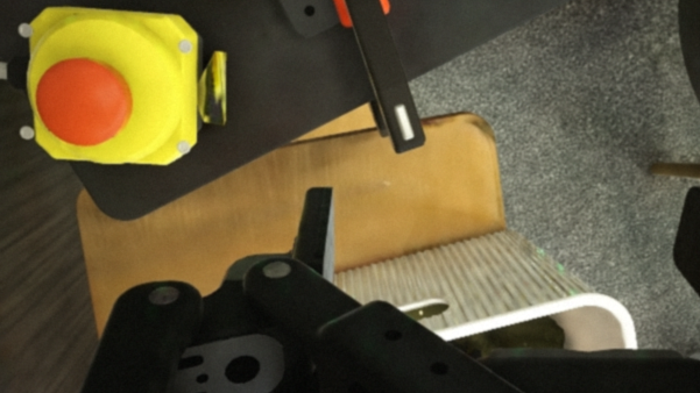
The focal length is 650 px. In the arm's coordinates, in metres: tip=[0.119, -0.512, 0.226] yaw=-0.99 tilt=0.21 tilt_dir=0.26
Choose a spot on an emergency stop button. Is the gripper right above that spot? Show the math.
Emergency stop button: at (107, 58)
Going straight down, the gripper lands at: (416, 117)
Gap right in the picture ≈ -0.137 m
Gap up in the picture ≈ 0.030 m
Picture right, in the arm's axes = (cos(yaw), sin(yaw)) = (cos(-0.99), sin(-0.99)) = (0.549, -0.836)
Picture up, in the arm's axes = (-sin(yaw), cos(yaw)) = (0.836, 0.549)
Move = gap right × picture right + gap up × picture up = -0.137 × (0.549, -0.836) + 0.030 × (0.836, 0.549) = (-0.050, 0.131) m
Goal = tip + move = (0.119, -0.512) + (-0.050, 0.131) = (0.069, -0.381) m
Length of the move = √((-0.050)² + 0.131²) = 0.140 m
Lined up (within 0.02 m)? 0.140 ≥ 0.02, so no
